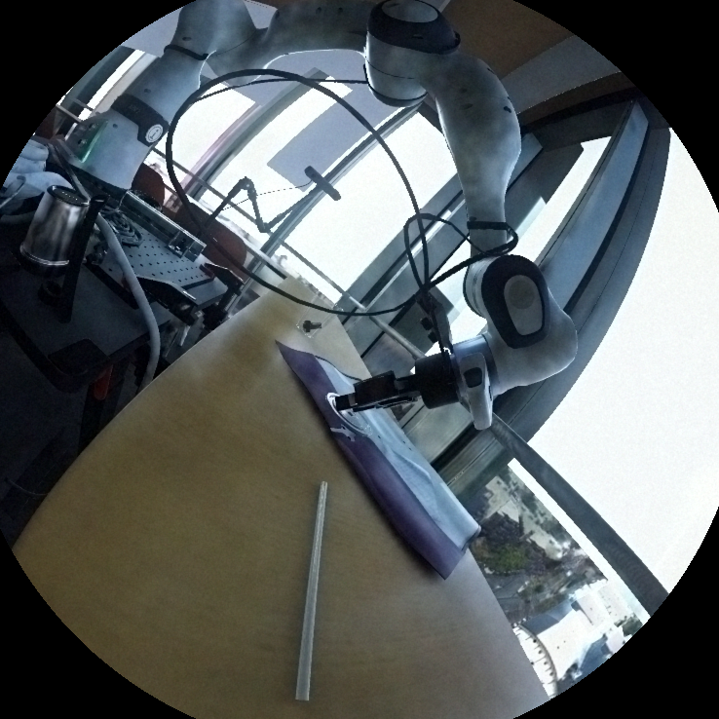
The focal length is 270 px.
Question: So how far away from us is the light grey-blue cable seen at (156, 334) in this picture? Reply in plain English.
Answer: 22 cm.

Question: From the camera's point of view, is the metal cup seen at (64, 259) or the white straw seen at (306, 631) farther away? Reply in plain English.
Answer: The metal cup is further.

Question: Is the point at (412, 600) nearer to the point the photo was taken from than the grey cable seen at (117, 219)? Answer yes or no.
Answer: Yes

Question: I want to know how far the point at (191, 397) is from the camera. Reply in plain English.
Answer: I'd estimate 21 cm.

Question: From the camera's point of view, which is nearer: the point at (200, 623) or the point at (519, 309)? Reply in plain English.
Answer: Looks like the point at (200, 623).

Question: How far away does the point at (110, 320) sit from the point where this was shot? Reply in plain English.
Answer: Approximately 18 cm.

